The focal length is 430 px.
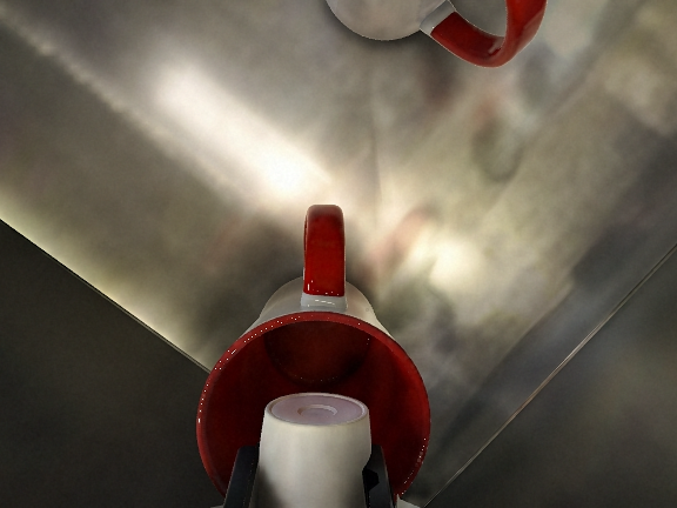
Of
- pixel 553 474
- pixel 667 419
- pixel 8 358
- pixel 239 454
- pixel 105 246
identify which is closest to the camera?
pixel 239 454

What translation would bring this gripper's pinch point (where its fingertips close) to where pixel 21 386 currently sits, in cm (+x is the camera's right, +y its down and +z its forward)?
(-12.1, -2.3, 1.8)

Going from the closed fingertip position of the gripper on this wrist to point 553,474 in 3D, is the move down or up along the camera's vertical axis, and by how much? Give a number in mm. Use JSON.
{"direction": "down", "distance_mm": 40}

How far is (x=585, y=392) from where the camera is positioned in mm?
250

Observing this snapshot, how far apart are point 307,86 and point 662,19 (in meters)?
0.203

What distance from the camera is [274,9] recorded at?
0.245m

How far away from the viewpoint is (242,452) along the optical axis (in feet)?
0.475

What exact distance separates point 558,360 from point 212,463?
8.74 inches

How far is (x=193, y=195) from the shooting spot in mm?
257

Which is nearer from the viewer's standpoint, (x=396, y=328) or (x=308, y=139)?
(x=308, y=139)

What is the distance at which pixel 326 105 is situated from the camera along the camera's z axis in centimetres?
25.4

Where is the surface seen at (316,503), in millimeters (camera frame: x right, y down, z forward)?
(-7, 76, 130)

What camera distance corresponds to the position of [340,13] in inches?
9.12

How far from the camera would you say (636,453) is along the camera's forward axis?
8.00 inches

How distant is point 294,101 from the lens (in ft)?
0.828

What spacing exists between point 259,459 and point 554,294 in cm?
21.1

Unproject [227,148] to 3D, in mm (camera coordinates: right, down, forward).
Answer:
(-66, -63, 254)

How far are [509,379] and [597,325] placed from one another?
64 millimetres

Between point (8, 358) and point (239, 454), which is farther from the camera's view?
point (8, 358)

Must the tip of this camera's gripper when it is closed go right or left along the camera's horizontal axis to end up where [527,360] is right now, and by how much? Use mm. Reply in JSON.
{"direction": "right", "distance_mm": 129}

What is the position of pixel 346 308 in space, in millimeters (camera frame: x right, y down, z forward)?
(3, 22, 174)

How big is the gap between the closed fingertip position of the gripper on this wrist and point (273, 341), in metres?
0.120

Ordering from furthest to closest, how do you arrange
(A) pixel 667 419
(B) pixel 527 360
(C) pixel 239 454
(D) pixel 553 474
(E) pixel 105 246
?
(B) pixel 527 360
(E) pixel 105 246
(D) pixel 553 474
(A) pixel 667 419
(C) pixel 239 454

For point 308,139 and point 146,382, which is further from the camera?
point 308,139

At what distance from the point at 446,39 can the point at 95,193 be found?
0.707 ft

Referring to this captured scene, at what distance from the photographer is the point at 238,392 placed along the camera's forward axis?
0.197m

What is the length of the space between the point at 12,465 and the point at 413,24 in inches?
10.23
